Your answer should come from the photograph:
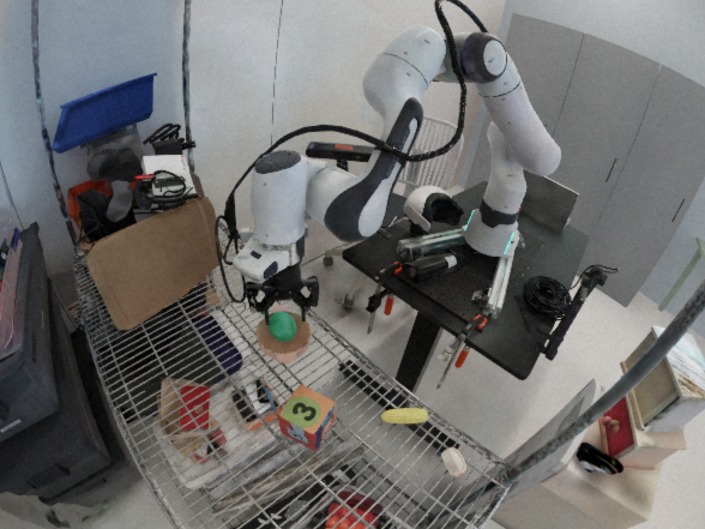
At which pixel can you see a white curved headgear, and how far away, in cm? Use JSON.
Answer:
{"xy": [415, 209], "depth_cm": 90.4}

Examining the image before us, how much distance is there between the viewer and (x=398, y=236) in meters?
1.046

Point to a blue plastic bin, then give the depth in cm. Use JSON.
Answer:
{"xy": [107, 109], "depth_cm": 68.5}

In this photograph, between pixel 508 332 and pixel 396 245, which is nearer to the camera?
pixel 508 332

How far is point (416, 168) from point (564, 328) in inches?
57.18

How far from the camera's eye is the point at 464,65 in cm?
50.3

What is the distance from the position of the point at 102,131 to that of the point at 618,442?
4.669ft

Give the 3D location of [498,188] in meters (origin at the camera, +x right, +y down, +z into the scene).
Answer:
(0.391, -0.205, 0.817)

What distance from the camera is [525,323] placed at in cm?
78.7

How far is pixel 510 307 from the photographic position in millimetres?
834

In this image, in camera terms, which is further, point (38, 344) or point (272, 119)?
point (272, 119)

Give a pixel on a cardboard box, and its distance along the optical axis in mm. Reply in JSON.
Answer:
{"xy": [125, 270], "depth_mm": 662}

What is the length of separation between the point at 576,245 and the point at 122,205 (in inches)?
61.84

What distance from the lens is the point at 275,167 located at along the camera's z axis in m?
0.449

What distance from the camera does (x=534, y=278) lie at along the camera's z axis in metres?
0.881

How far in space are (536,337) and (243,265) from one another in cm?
71.6

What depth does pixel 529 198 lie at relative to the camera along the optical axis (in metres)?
1.236

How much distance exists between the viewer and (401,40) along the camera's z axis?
48.1 cm

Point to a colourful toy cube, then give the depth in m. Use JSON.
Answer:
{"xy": [299, 418], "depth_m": 0.512}

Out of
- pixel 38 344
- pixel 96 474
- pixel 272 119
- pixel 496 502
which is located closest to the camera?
pixel 496 502

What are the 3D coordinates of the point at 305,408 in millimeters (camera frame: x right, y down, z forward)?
(-85, 244, 527)
